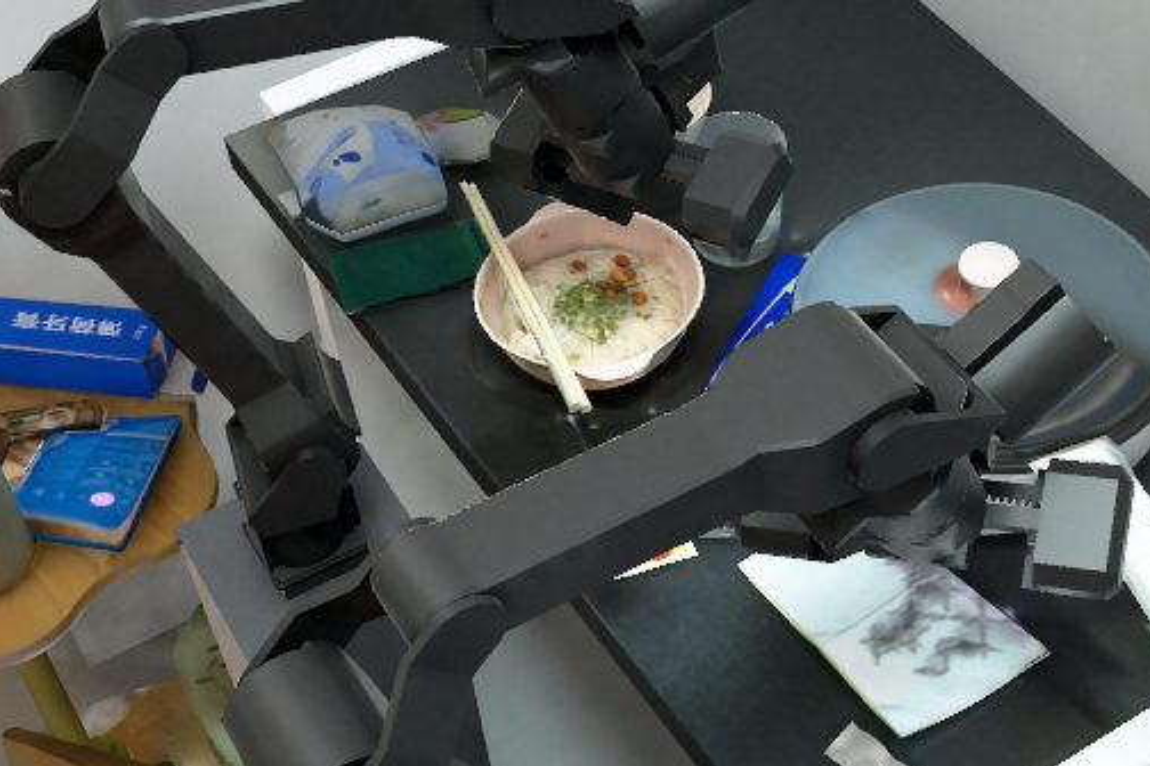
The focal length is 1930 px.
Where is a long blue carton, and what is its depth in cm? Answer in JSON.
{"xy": [21, 345], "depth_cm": 156.6}
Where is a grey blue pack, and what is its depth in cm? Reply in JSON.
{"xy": [370, 160], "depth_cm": 143.4}
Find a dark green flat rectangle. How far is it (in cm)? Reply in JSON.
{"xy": [459, 240], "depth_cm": 145.4}
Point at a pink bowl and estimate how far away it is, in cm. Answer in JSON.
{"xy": [562, 219], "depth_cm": 139.2}
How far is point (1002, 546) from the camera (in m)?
1.246
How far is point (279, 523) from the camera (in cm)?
118.8
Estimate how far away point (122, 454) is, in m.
1.518
